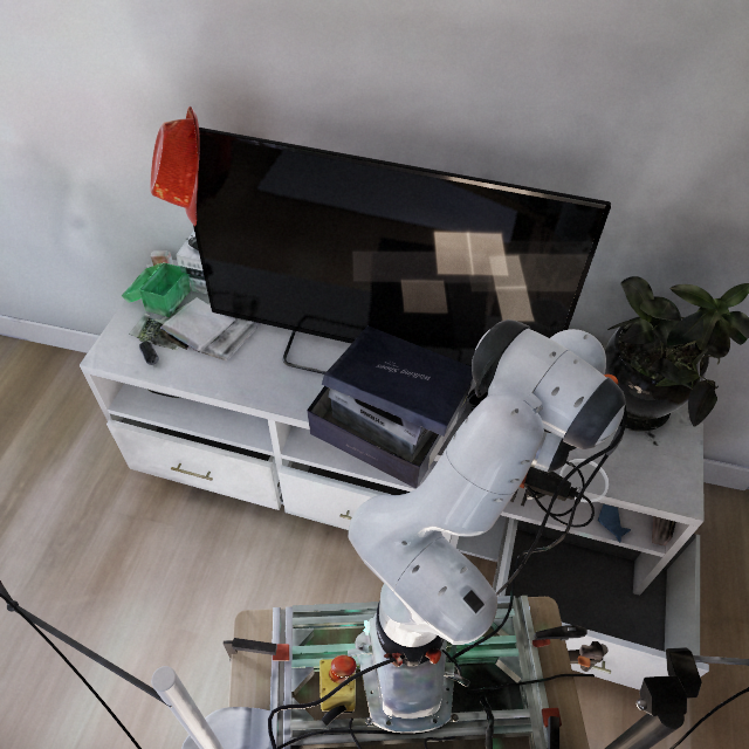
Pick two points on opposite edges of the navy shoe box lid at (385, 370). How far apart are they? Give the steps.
Actual size ≈ 31.1 cm
Edge pixels: (344, 353), (462, 403)
Size in the image = √((462 − 344)² + (403 − 353)²) = 128 px
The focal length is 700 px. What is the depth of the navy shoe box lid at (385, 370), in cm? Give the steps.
Distance from the camera = focal length × actual size ÷ size in the image = 700 × 31.1 ÷ 128 = 170.1 cm
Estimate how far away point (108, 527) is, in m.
2.254
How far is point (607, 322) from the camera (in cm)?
193.9
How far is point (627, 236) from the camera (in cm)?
170.7
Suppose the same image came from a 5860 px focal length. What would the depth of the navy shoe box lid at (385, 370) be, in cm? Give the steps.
Distance from the camera = focal length × actual size ÷ size in the image = 5860 × 31.1 ÷ 128 = 1423.8 cm
